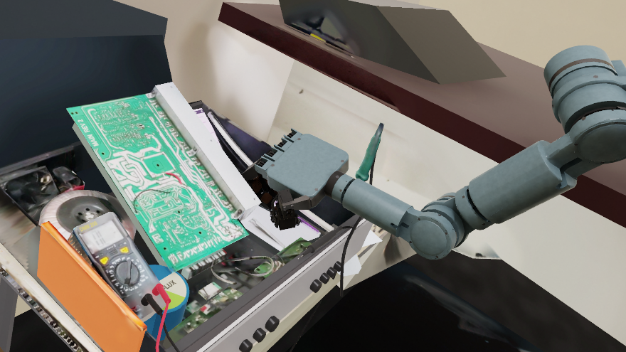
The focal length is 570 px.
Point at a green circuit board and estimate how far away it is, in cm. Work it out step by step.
Position in the image: (184, 173)
Edge pixels: (123, 97), (225, 257)
Size in the image = sqrt((225 - 123)^2 + (257 - 97)^2) = 190 px
Actual size: about 30.2 cm
Depth = focal length * actual size / size in the image = 570 * 30.2 / 190 = 90.6 cm
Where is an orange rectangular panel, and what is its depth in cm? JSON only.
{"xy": [82, 286], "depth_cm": 67.0}
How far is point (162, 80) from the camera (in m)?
1.176
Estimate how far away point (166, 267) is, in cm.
74.9
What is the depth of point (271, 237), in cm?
91.5
